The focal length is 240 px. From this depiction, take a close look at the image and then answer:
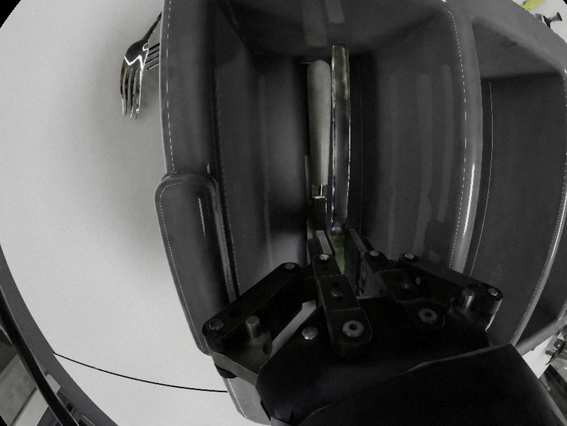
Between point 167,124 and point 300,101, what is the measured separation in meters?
0.111

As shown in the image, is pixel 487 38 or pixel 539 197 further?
pixel 539 197

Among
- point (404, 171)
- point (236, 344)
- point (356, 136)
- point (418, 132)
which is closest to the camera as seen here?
point (236, 344)

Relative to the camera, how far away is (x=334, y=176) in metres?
0.144

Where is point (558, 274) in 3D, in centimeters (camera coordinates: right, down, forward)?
(33.5, 7.1, 14.5)

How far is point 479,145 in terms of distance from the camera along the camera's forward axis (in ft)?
0.274

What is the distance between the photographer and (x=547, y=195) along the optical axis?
10.6cm

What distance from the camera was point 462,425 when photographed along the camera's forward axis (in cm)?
1.8

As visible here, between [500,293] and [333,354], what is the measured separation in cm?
8.0

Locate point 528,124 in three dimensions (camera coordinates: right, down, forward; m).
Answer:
(0.200, -0.076, 0.115)

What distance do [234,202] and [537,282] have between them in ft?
0.794

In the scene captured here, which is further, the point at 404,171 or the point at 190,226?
the point at 404,171

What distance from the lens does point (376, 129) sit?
0.158 meters

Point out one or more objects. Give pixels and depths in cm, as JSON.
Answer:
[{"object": "knife", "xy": [318, 125], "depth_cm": 16.3}, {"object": "silver fork", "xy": [139, 57], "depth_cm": 13.9}]

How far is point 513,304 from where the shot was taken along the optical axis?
0.137m

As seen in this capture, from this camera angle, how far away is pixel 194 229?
0.086m

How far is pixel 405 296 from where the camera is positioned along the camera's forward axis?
76 millimetres

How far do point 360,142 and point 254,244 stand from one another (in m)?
0.107
